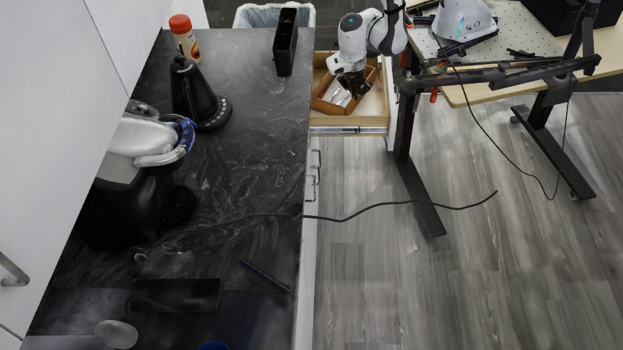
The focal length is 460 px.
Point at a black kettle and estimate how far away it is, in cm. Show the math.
Pixel: (185, 103)
Opposite edges: (171, 101), (212, 90)
Size in the image = sqrt((212 - 171)^2 + (101 - 90)^2) = 42 px
Actual size: about 12.7 cm
Depth = focal length * actual size / size in the image = 460 * 12.7 / 42 = 139.1 cm
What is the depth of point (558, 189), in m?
2.31
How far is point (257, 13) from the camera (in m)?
2.21
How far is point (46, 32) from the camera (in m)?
0.63
